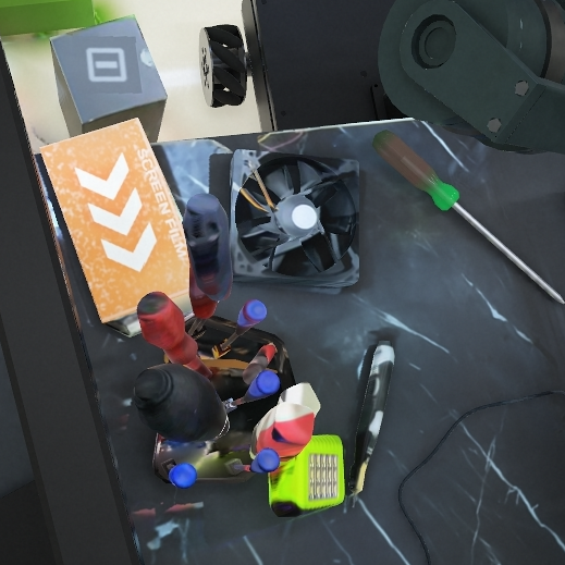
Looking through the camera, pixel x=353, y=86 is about 152.8 centimeters away.
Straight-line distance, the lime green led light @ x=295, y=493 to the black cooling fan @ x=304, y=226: 25.8 centimeters.
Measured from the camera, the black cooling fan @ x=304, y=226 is 80.1 centimeters away.
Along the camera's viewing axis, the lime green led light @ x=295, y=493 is 66.7 centimeters out.
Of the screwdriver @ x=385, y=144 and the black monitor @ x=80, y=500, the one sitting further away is the screwdriver.
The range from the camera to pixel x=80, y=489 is 32.3 centimeters.
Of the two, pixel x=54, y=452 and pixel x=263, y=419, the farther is pixel x=263, y=419.
